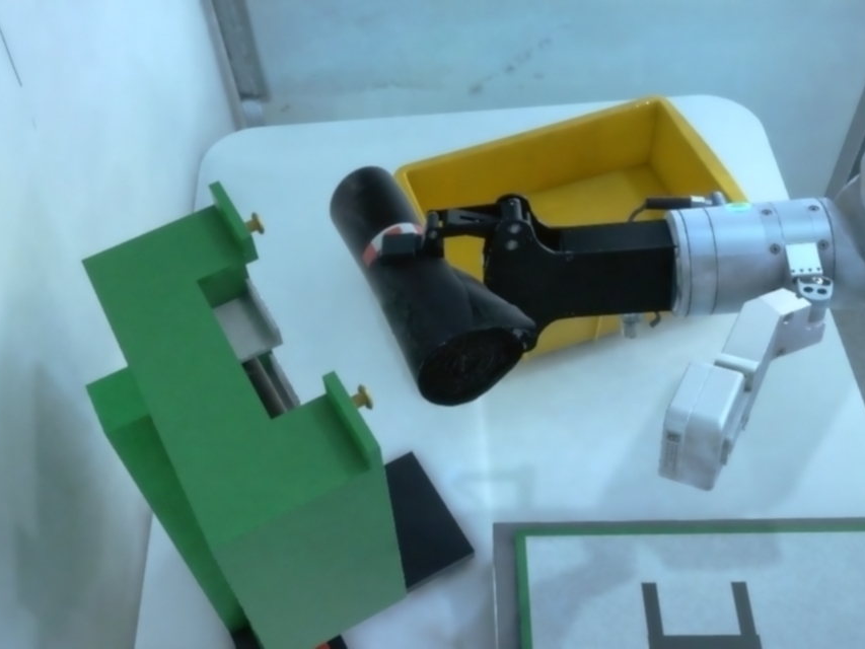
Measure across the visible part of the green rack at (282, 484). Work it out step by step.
Real size: about 23.1 cm
Opposite edges: (129, 240), (367, 618)
Size in pixels = sqrt((367 - 129)^2 + (618 - 240)^2) = 447 px
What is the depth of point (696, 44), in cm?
103.1
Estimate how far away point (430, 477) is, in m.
0.708
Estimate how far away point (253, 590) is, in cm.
43.6
